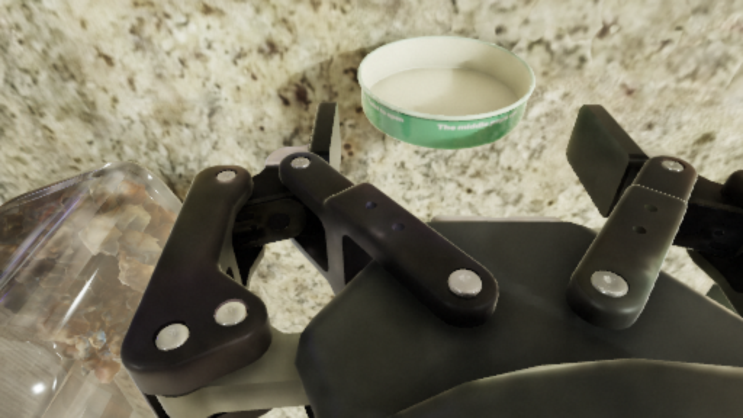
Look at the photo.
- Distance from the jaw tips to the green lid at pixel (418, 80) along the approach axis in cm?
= 5.0
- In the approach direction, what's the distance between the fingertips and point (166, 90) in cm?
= 6.4
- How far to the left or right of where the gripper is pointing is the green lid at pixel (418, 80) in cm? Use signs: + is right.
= -0.8
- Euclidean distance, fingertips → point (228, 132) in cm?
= 13.5
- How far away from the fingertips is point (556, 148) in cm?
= 11.3
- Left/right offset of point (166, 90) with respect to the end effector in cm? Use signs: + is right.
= -13.9
